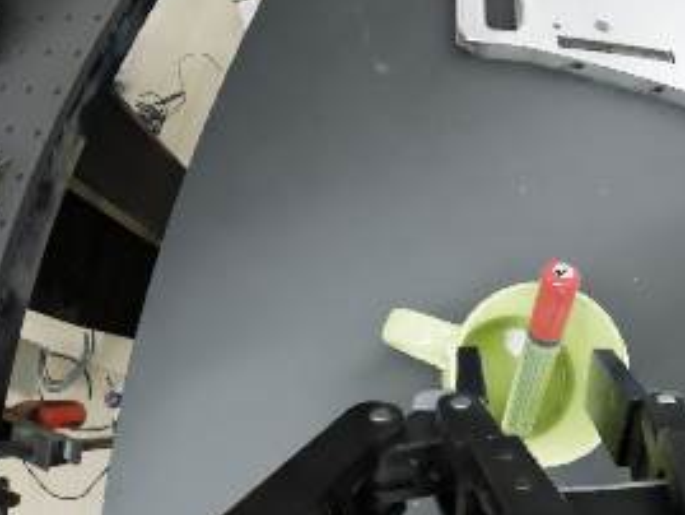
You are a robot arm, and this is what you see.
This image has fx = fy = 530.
Which one is less deep in the scene, the marker located at (536, 360) or pixel (403, 187)?

I'd say the marker located at (536, 360).

Please compute the straight-line distance between the silver metal plate located at (673, 11) and pixel (322, 383). I need it in centimetres.

Around 40.1 cm.

Pixel (395, 472) is it farther from camera than the silver metal plate located at (673, 11)?

No.

Can you tell me which is farther away, pixel (296, 164) or pixel (642, 348)?

It would be pixel (296, 164).

Judging from the image, how far is pixel (296, 164) from the marker located at (536, 360) (centimetres)?

Around 21.5 cm, point to point.

Range to pixel (589, 57) (centimetres)?

It's roughly 34.0 cm from the lens.

Report the depth value at pixel (215, 307). I need it in centimetres.

Somewhere near 35.1 cm.

Estimate how far pixel (642, 348) lies from pixel (395, 472) in the physical scene. I need it in centimetres.

26.7 cm

